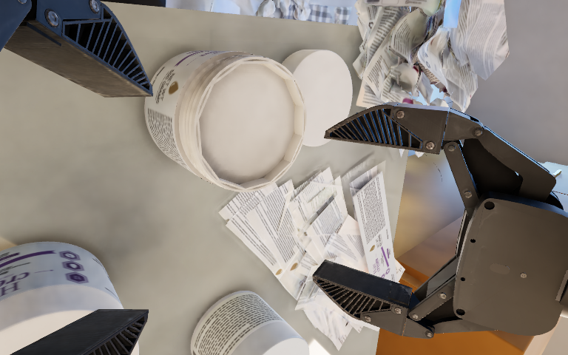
The spot at (x=369, y=135) has a depth from the camera of 20.0 cm.
The estimated depth of the spot at (x=222, y=309) from the camera is 35.4 cm.
Measured from the camera, the spot at (x=298, y=72) sits behind the spot at (x=70, y=44) by 20.3 cm.
In this image, the depth of the spot at (x=290, y=213) is roughly 39.9 cm.
